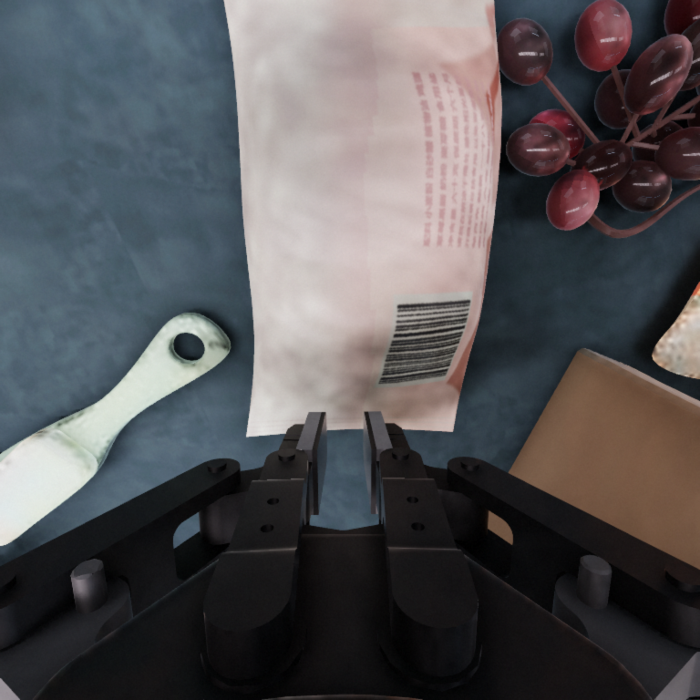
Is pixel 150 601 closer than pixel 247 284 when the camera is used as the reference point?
Yes

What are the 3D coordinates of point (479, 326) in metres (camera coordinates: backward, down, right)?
(-0.191, -0.011, 0.062)

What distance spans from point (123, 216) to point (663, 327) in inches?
10.13

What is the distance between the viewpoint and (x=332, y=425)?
17.7 cm

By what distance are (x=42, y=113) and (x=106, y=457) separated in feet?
0.509

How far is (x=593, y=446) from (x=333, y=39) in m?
0.174

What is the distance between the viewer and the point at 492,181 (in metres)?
0.144

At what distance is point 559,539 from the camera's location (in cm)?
8.0

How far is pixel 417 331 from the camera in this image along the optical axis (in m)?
0.142

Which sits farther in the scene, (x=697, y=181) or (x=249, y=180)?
(x=697, y=181)

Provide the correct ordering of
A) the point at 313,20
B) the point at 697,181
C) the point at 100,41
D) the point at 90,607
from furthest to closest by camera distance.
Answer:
the point at 697,181 → the point at 100,41 → the point at 313,20 → the point at 90,607

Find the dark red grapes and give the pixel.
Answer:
[615,168]

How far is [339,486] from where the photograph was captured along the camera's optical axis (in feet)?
0.692

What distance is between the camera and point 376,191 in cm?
13.1

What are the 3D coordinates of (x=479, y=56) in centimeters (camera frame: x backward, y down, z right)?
(-13.7, -10.1, 4.5)

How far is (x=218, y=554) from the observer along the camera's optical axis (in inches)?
4.04

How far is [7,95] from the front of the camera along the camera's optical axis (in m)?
0.160

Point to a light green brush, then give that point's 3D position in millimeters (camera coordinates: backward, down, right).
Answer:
(46, 452), at (-178, 46, -136)

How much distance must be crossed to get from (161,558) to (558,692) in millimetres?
78
